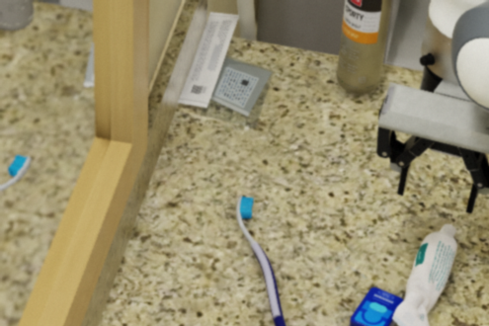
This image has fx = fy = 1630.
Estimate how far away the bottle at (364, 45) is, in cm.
188.9
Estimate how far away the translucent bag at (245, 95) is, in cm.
188.6
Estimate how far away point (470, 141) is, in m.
1.440
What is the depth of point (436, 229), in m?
1.758
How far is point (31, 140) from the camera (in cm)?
126.6
